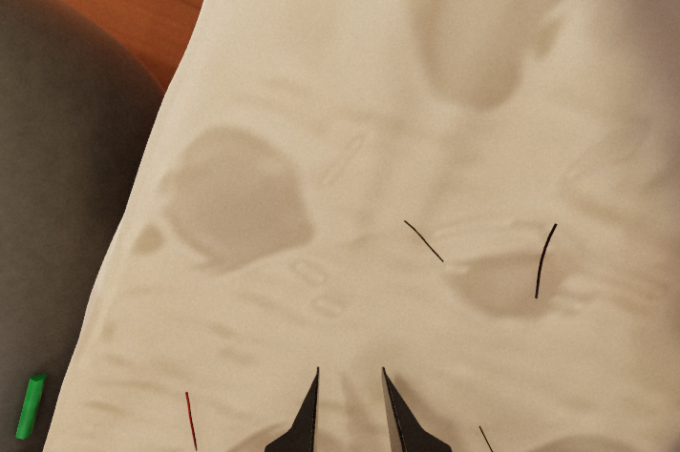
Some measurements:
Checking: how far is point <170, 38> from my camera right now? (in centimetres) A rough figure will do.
about 42 cm
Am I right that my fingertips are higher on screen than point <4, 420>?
yes
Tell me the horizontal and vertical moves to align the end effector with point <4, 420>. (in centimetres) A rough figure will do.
left by 21 cm / down by 10 cm
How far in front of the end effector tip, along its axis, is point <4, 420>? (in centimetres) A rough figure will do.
about 7 cm
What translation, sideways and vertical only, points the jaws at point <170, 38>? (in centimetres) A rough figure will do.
left by 20 cm / up by 16 cm
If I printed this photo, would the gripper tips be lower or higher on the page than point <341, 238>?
lower
